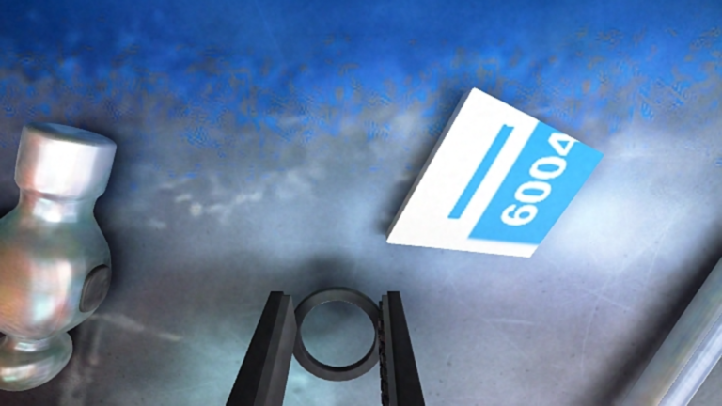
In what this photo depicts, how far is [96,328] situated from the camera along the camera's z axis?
0.148m

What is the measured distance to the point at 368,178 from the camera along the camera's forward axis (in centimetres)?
13.8

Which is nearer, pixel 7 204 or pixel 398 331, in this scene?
pixel 398 331

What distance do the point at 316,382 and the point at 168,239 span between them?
0.316 feet

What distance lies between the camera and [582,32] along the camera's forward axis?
0.424 feet

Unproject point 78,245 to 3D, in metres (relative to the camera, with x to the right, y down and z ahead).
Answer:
(-0.109, 0.016, 0.121)

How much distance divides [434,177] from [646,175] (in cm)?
9.6

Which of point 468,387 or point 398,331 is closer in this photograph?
point 398,331

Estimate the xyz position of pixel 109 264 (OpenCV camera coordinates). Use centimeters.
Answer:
(-10.7, 2.6, 13.5)

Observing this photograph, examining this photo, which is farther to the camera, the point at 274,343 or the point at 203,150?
the point at 203,150

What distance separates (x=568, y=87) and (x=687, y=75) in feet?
0.163

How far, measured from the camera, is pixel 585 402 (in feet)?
0.510

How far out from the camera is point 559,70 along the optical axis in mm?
132

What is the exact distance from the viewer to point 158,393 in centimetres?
15.4

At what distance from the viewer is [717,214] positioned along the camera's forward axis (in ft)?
0.463

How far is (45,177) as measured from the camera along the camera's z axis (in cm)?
11.1

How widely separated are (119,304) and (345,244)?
10.9cm

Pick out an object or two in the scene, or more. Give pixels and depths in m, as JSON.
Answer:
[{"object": "hammer", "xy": [77, 167], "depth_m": 0.115}, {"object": "dark grey ring", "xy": [314, 299], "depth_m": 0.122}]
